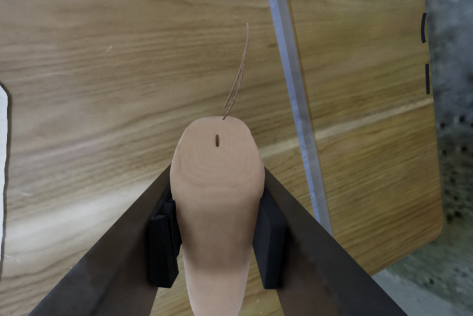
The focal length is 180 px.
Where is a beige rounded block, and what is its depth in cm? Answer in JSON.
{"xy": [223, 188], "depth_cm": 4.3}
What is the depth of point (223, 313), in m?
0.075
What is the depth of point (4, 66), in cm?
13.9
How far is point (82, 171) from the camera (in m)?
0.158
